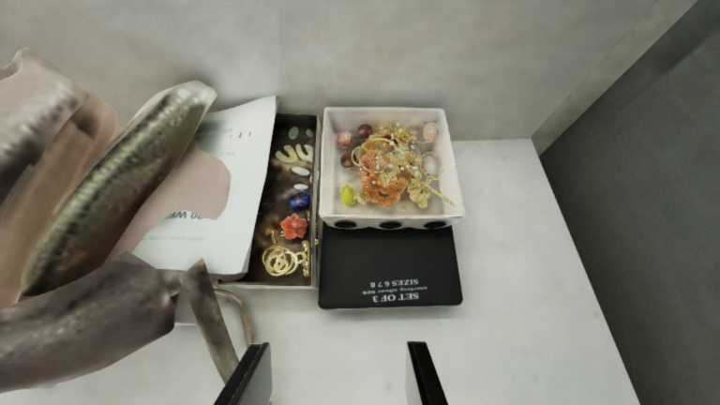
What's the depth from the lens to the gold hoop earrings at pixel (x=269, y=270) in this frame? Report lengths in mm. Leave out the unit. 197
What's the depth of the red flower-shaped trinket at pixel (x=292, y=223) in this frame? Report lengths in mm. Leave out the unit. 203
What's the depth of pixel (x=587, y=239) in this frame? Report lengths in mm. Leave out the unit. 269
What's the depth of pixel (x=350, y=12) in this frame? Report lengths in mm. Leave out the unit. 173
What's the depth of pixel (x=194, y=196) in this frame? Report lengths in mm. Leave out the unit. 189
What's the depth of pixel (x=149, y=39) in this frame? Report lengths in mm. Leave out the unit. 183
